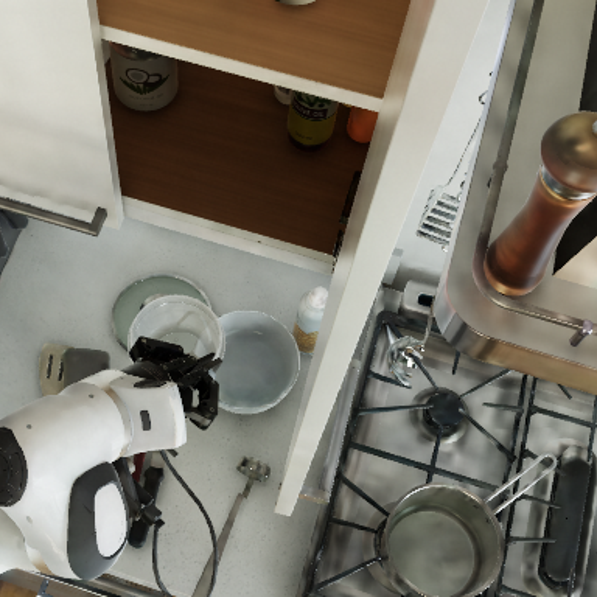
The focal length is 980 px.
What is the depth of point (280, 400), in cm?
163.1
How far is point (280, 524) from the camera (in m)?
1.591
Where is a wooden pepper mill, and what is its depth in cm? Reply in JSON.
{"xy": [548, 202], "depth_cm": 74.7}
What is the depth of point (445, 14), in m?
0.373
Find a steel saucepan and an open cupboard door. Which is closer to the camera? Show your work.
Steel saucepan: at (459, 549), depth ~ 153.3 cm
Open cupboard door: at (417, 118), depth ~ 43.1 cm
Compare the depths: 43.1 < 153.3
Answer: open cupboard door
